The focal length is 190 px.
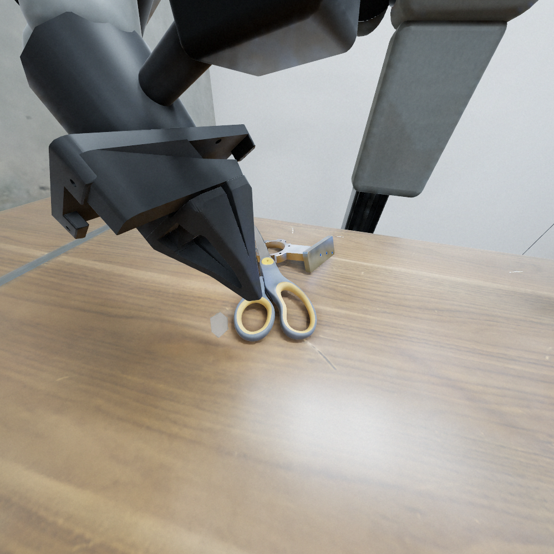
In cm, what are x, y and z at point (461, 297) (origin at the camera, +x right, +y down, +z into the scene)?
(23.8, 2.7, 24.8)

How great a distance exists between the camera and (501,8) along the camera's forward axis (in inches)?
11.09

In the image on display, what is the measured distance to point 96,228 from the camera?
0.331 meters

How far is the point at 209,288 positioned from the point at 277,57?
211 mm

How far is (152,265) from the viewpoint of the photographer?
0.263 metres

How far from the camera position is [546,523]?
0.361ft

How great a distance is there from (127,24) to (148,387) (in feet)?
0.687

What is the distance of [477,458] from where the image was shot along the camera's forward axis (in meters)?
0.130

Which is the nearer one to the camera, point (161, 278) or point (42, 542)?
point (42, 542)

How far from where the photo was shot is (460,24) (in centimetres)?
30.8

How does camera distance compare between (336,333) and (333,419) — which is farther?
(336,333)

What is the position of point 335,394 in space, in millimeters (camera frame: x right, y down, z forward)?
(47, 94, 154)

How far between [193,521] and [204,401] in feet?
0.186

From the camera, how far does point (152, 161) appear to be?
0.075 meters

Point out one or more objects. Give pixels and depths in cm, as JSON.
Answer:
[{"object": "metal clamp bracket", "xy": [309, 258], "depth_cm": 25.7}, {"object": "scissors", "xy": [268, 281], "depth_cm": 22.3}]

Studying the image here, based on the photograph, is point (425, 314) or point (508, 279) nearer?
point (425, 314)

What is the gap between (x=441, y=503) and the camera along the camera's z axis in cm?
11.4

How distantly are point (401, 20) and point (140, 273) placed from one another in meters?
0.593
